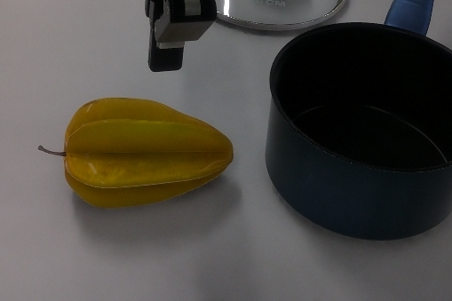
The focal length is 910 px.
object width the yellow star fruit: 0.098 metres
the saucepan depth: 0.628 metres
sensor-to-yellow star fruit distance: 0.655 metres
